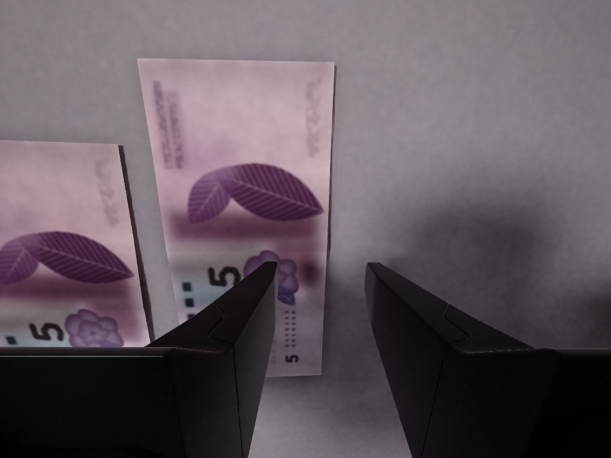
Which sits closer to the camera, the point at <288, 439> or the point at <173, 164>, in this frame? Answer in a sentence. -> The point at <173, 164> is nearer.
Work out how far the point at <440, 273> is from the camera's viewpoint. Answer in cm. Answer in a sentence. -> The camera is 14.5 cm from the point at <440, 273>.
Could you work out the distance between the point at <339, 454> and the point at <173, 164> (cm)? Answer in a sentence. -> I'd say 17.8 cm.
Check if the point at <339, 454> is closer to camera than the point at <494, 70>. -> no
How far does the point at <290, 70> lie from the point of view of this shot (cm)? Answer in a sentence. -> The camera is 10.9 cm from the point at <290, 70>.
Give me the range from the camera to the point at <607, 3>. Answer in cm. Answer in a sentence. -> It's roughly 10.9 cm from the lens.
